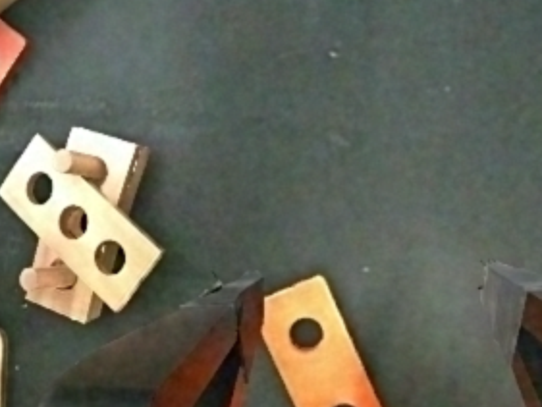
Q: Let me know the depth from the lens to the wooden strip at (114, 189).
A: 19.3 cm.
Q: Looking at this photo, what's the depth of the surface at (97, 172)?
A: 19.3 cm.
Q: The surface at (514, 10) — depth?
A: 19.2 cm.
